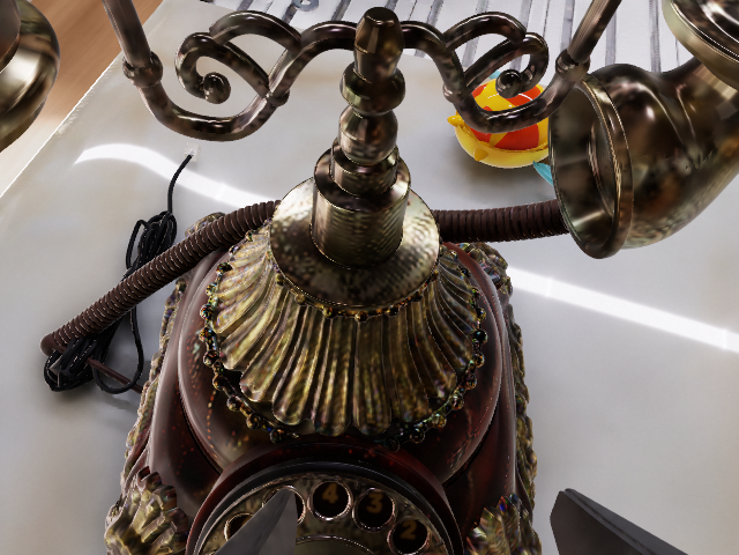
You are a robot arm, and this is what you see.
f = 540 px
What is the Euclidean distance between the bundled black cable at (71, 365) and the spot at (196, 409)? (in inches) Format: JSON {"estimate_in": 4.6}
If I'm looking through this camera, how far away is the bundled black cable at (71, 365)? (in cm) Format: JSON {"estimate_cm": 26.8}
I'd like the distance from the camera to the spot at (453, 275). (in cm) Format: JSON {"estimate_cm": 19.5}
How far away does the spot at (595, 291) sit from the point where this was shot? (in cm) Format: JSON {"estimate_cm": 33.8}
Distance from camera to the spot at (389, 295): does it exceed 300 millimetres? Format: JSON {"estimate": false}
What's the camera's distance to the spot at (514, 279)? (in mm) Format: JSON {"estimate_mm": 338}
